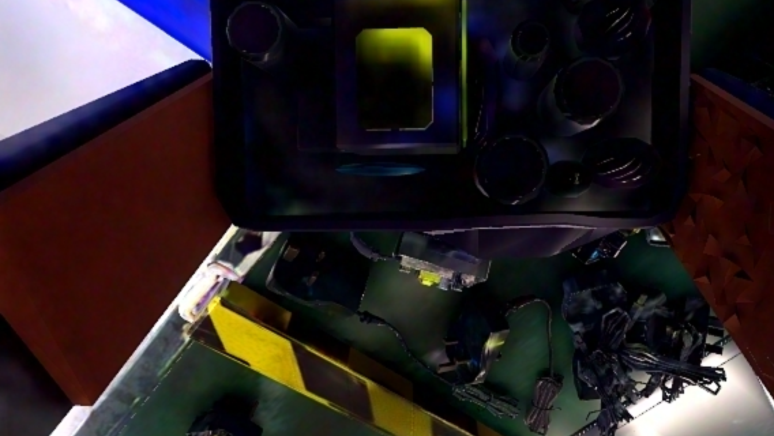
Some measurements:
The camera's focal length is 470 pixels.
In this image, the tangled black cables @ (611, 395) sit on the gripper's right.
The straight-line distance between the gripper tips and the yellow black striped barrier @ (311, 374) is 39.2 cm.
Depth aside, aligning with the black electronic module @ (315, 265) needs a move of 10.6 cm left and 19.4 cm down.
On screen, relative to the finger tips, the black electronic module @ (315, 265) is lower.
